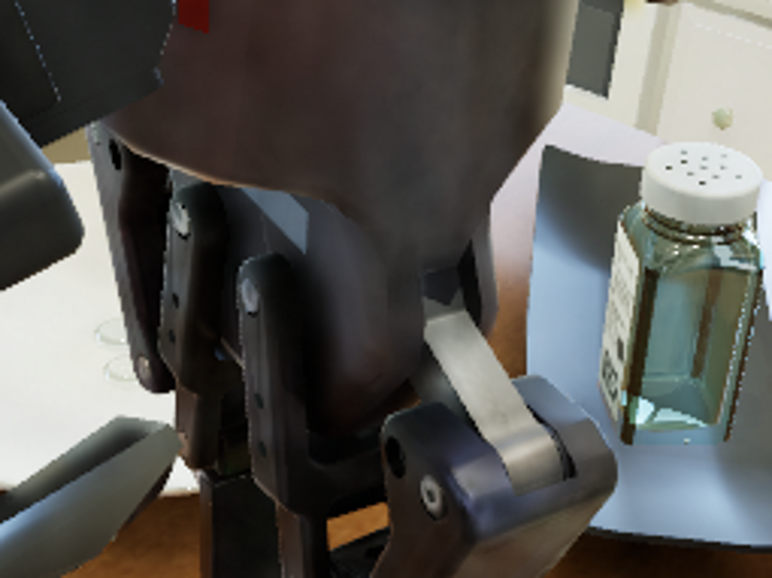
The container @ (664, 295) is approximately 2.1 inches in width.
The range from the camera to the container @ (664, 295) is 18.2 inches.
